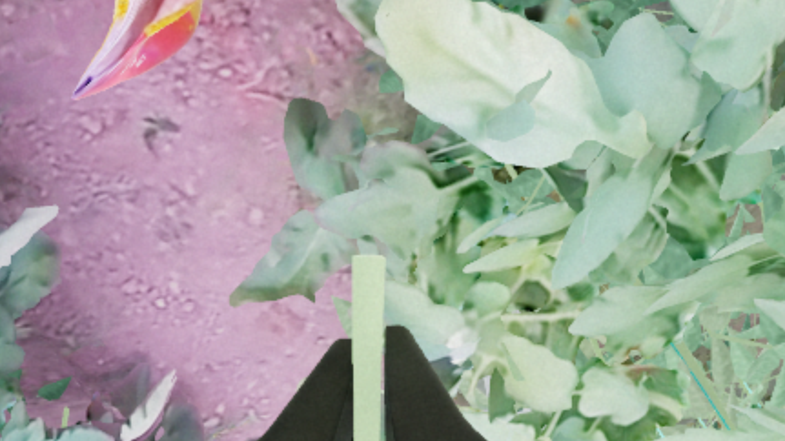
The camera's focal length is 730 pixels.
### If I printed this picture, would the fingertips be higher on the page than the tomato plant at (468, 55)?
No.

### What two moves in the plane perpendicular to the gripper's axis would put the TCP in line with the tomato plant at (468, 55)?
Right: 0.040 m and down: 0.030 m.

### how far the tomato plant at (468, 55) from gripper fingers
~0.250 m.

